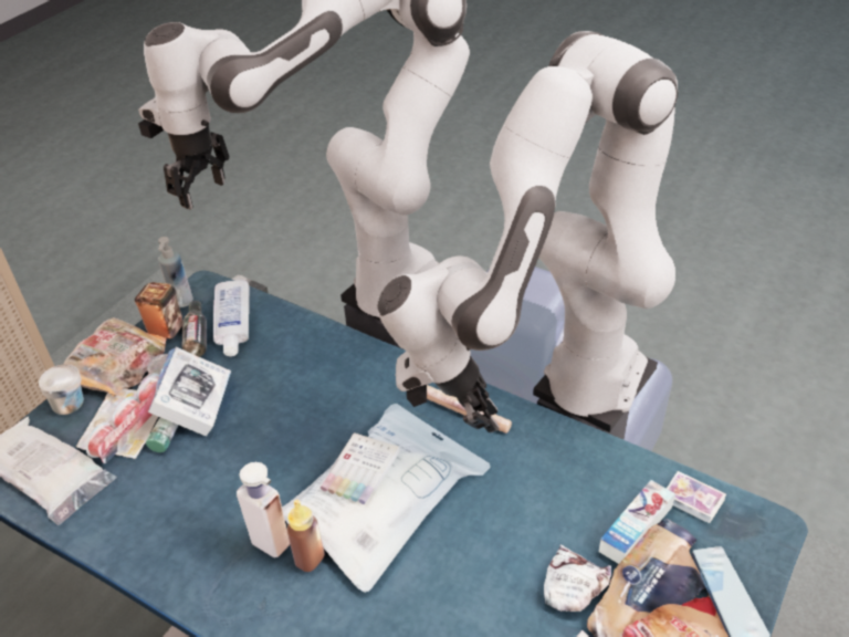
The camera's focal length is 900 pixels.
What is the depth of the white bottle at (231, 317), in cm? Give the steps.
Actual size ≈ 7.6 cm
Edge pixels: (213, 317), (248, 318)
Size in the image = √((248 − 213)² + (318 − 317)²) = 35 px
Depth = focal length × actual size / size in the image = 900 × 7.6 / 35 = 195.4 cm
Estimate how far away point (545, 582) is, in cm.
145.5
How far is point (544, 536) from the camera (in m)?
1.548
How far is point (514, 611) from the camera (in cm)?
144.9
